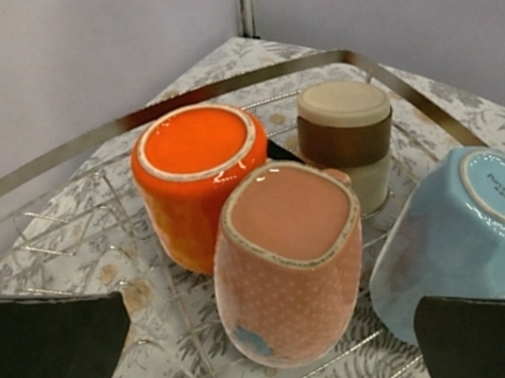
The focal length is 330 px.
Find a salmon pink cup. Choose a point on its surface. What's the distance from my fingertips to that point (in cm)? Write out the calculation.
Where the fingertips would meet: pixel (266, 293), depth ~ 8.6 cm
Salmon pink cup: pixel (313, 263), depth ~ 11.0 cm
Ahead = object depth - fingertip depth = 11.0 - 8.6 = 2.4 cm
Right of the fingertips ~ 1.6 cm
Down from the fingertips ~ -0.5 cm
Total distance = sqrt(ahead**2 + right**2 + down**2) = sqrt(2.4**2 + 1.6**2 + (-0.5)**2) = 2.9 cm
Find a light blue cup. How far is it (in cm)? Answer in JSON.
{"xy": [498, 204], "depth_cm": 11.7}
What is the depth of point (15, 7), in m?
0.191
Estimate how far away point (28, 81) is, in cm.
24.4
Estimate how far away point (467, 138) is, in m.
0.187
